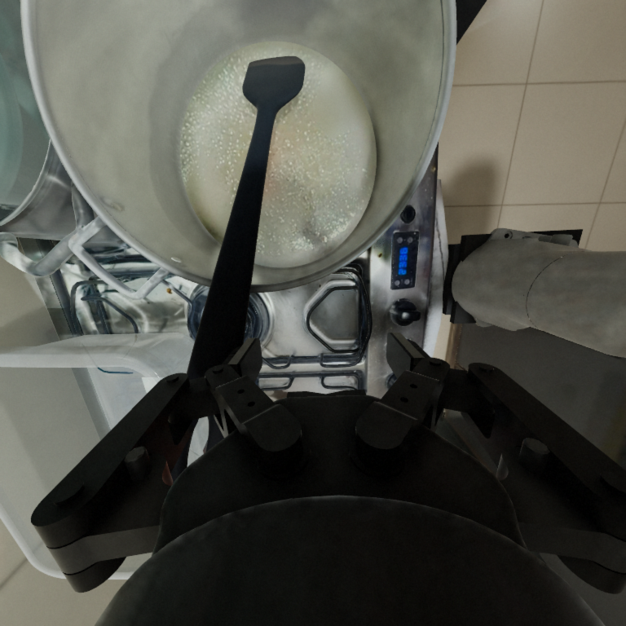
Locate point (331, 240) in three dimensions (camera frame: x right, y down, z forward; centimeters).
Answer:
(2.6, -10.2, 30.2)

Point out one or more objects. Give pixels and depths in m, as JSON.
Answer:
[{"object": "black spatula", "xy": [227, 322], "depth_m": 0.148}]

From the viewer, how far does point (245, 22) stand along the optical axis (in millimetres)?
229

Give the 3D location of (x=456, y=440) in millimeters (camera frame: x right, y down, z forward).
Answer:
(862, 764, 1296)

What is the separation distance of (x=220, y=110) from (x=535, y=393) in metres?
1.242

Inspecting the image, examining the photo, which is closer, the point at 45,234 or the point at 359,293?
the point at 45,234

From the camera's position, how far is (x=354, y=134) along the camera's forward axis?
0.884ft

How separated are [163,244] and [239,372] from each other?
161mm

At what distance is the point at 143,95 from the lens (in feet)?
0.717

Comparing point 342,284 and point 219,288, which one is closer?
point 219,288

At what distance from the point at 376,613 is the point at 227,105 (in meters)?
0.389

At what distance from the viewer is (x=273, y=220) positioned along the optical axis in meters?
0.298

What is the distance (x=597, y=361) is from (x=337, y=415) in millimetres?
1015

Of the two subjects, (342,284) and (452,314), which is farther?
(452,314)

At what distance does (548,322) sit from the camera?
0.267 meters

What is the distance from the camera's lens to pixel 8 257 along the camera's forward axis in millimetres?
192

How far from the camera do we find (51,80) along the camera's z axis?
152 mm

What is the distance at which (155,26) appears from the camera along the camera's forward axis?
0.645 ft
